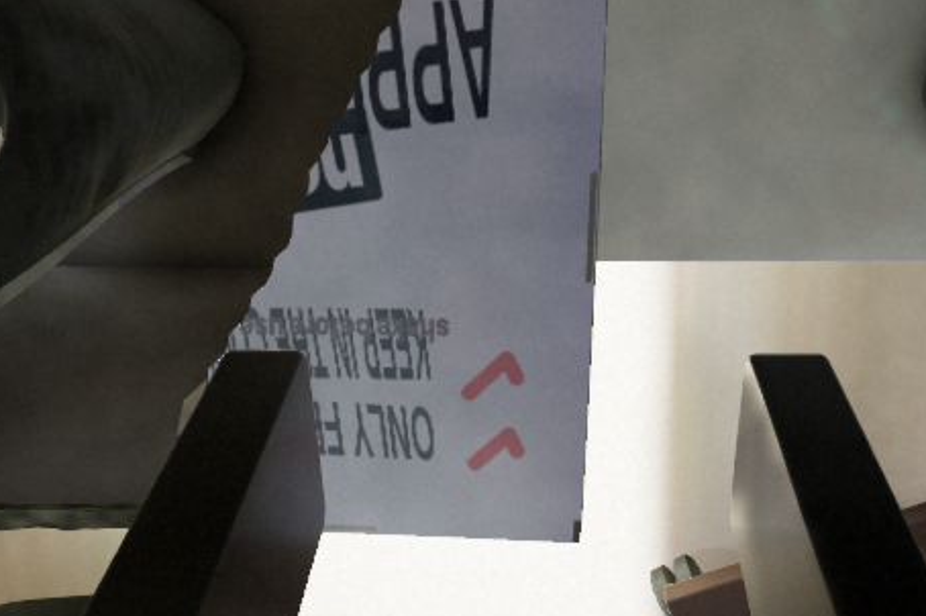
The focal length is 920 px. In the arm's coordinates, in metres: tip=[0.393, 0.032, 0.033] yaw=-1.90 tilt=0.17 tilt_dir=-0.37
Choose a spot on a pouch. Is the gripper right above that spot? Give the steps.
Pouch: at (21, 66)
Going straight down, the gripper lands at: (531, 257)
Offset right in the image ≈ -0.098 m
Offset up in the image ≈ 0.025 m
Image right, in the arm's axes = (cos(yaw), sin(yaw)) = (cos(-1.90), sin(-1.90)) = (-0.323, -0.946)
Image up, in the arm's axes = (-sin(yaw), cos(yaw)) = (0.946, -0.323)
Move = offset right × image right + offset up × image up = -0.098 × (-0.323, -0.946) + 0.025 × (0.946, -0.323) = (0.055, 0.085) m
New position = tip + move = (0.393, 0.032) + (0.055, 0.085) = (0.448, 0.117) m
Length of the move = √(0.055² + 0.085²) = 0.101 m
Lined up (within 0.02 m)? 0.101 ≥ 0.02, so no
